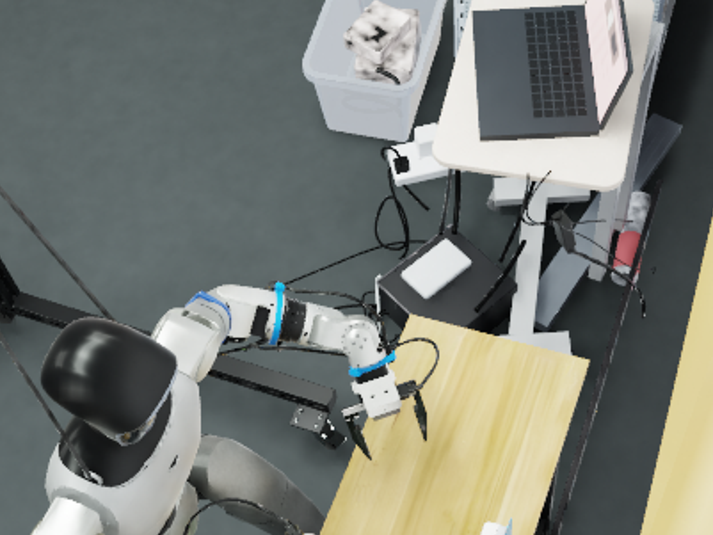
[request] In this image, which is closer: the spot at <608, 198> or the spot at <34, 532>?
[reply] spot at <34, 532>
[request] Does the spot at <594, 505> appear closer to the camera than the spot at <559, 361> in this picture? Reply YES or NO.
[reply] NO.
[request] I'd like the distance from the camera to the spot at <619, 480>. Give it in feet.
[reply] 8.4
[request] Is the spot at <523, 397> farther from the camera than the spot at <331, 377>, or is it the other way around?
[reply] spot at <331, 377>
